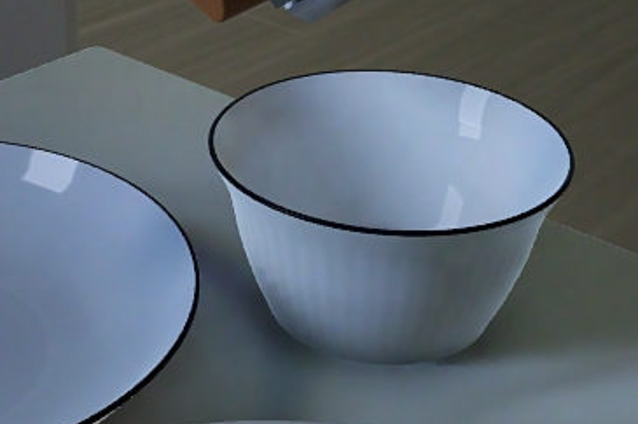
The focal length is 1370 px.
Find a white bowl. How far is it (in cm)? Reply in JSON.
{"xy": [404, 264], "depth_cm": 38.4}
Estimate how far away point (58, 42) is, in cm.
179.1
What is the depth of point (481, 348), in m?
0.425
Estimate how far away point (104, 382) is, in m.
0.384
